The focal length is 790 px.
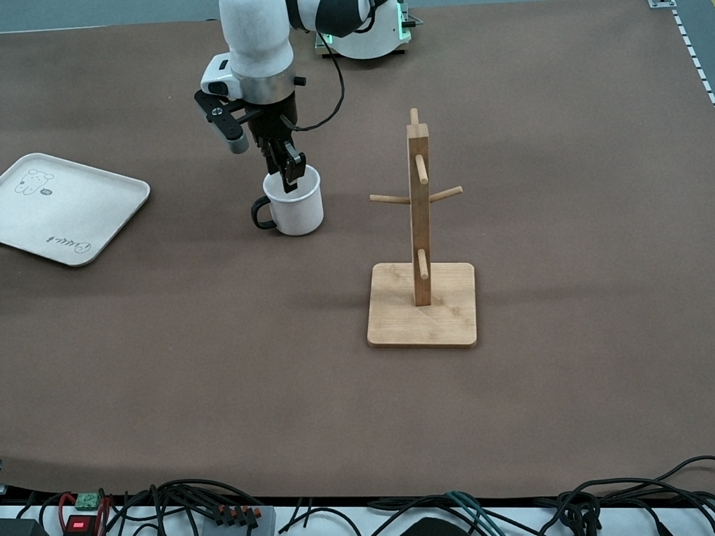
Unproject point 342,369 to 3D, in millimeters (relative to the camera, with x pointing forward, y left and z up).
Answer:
(1153, 22, -149)

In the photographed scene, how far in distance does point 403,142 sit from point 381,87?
7.31 inches

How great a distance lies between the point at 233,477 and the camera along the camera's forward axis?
105.1 centimetres

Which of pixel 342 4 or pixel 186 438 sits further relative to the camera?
pixel 186 438

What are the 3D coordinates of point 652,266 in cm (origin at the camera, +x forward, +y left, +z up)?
(123.6, -46.3, 0.3)

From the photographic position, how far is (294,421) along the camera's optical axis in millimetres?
1102

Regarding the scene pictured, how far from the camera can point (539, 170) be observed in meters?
1.41

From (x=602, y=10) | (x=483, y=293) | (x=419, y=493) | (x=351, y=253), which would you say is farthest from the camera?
(x=602, y=10)

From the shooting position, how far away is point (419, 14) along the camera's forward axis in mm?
1787

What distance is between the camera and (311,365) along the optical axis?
1163mm

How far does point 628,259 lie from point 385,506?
1.821 feet

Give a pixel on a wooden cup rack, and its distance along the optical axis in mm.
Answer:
(397, 312), 1199 mm

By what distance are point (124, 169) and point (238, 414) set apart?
62.0cm

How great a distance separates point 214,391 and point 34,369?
292 millimetres

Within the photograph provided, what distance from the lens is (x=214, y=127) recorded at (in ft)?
3.62

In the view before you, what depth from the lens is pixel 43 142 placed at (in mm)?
1586

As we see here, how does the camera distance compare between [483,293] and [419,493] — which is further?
[483,293]

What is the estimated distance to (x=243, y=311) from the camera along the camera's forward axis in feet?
4.08

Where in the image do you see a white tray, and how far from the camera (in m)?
(36, 221), 1.423 m
